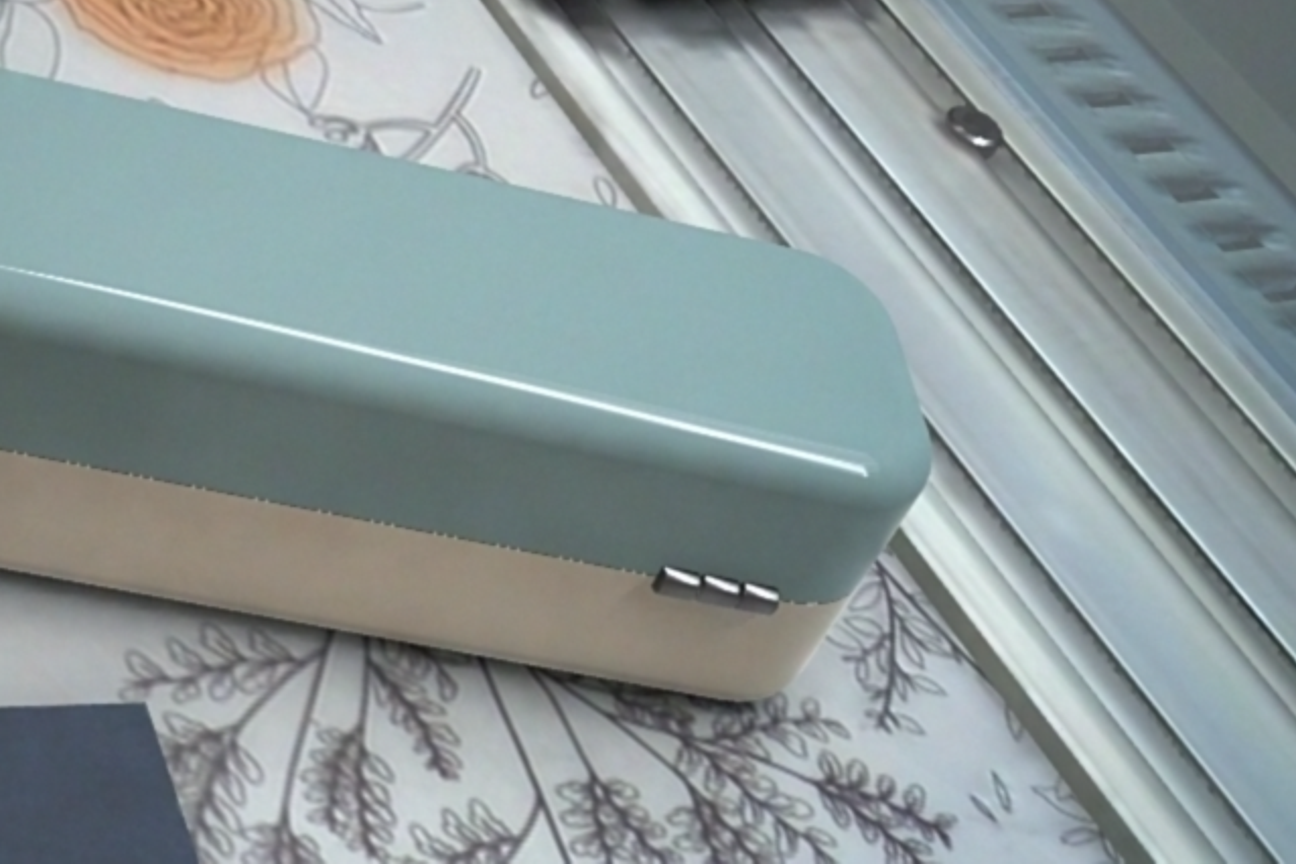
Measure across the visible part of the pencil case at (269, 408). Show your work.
Real size ≈ 5.5 cm
Opposite edges: (224, 608), (330, 142)
Size in pixels = sqrt((330 - 224)^2 + (608 - 142)^2) = 478 px
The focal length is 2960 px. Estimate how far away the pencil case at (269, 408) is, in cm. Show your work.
Depth = focal length * real size / size in pixels = 2960 * 5.5 / 478 = 34.1 cm
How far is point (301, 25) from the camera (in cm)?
43.4
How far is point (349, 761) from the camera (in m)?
0.330
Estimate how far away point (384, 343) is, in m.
0.318
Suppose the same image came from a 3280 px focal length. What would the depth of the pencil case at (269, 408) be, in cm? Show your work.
Depth = focal length * real size / size in pixels = 3280 * 5.5 / 478 = 37.7 cm
